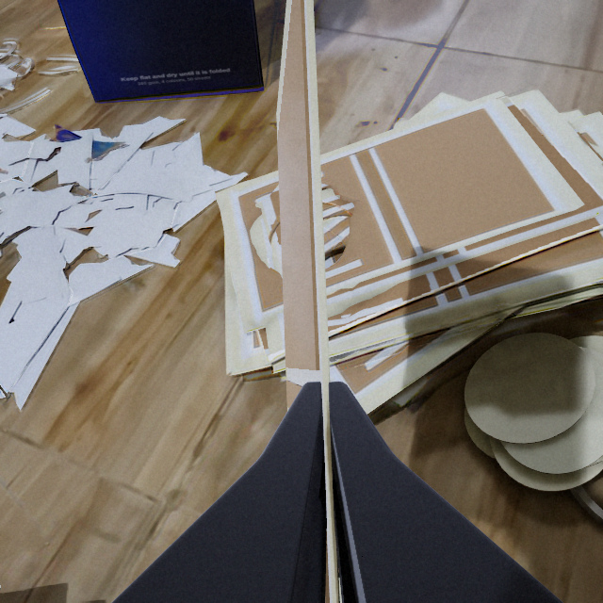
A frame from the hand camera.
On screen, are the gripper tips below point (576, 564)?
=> No.
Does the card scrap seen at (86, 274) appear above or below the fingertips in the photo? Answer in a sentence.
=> In the photo, the card scrap seen at (86, 274) is above the fingertips.
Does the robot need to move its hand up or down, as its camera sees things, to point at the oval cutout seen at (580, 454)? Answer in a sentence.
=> The gripper should go down.
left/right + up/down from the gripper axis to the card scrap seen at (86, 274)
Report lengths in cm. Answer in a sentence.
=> Move 19.4 cm to the left and 17.5 cm down.
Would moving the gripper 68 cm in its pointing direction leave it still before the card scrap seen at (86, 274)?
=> No.
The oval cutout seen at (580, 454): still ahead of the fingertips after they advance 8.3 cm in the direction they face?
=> Yes.
